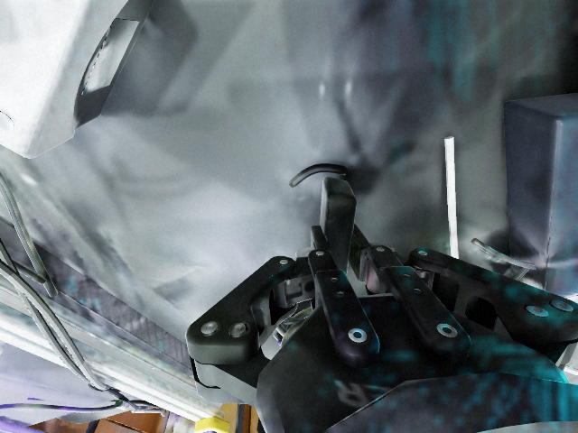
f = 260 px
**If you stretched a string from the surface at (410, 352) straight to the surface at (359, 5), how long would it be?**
143 millimeters

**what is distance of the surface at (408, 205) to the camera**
187 millimeters

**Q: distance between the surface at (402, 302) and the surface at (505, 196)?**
160 millimeters

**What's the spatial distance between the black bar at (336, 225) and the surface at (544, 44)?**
140 millimeters

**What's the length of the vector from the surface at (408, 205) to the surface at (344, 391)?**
152 millimeters

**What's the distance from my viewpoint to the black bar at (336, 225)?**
146 millimeters

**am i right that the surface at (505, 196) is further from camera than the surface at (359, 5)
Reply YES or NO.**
YES

